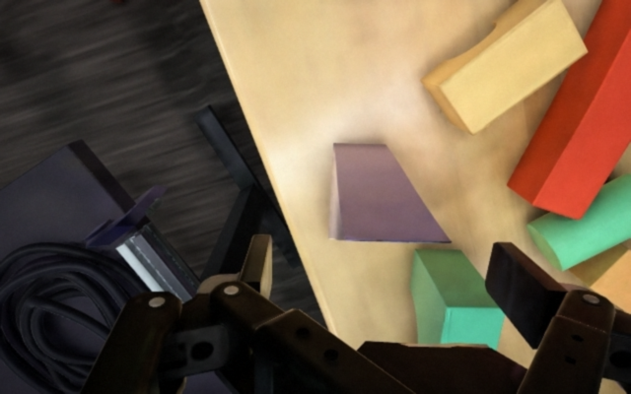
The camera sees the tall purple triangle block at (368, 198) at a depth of 17.7 cm.
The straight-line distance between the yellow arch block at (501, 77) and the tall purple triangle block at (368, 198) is 12.0 cm.
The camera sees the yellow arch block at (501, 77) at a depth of 22.9 cm.
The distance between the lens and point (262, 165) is 136.3 cm.
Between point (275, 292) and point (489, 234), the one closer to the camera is point (489, 234).
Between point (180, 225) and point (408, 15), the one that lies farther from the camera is point (180, 225).
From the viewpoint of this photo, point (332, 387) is 7.4 cm away.
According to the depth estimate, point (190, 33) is 120.5 cm from the camera.
